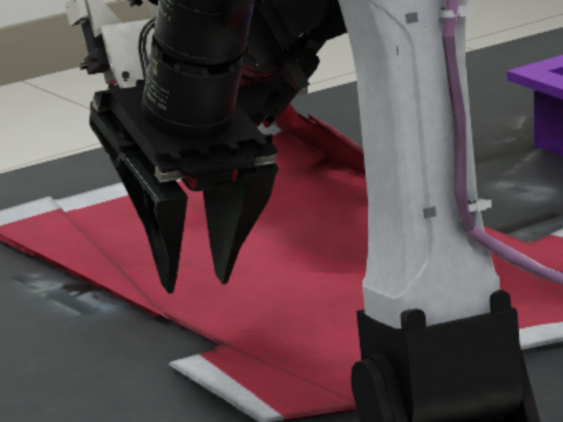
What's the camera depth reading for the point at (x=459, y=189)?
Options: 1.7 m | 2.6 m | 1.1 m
1.7 m
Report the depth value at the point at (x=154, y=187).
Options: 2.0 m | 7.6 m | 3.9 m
2.0 m
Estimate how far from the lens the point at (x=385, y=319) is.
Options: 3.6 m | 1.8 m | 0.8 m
1.8 m
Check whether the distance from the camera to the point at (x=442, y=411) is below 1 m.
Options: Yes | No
No
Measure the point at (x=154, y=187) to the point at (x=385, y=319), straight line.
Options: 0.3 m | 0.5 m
0.3 m
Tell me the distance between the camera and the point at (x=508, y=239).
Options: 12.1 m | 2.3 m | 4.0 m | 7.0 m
2.3 m
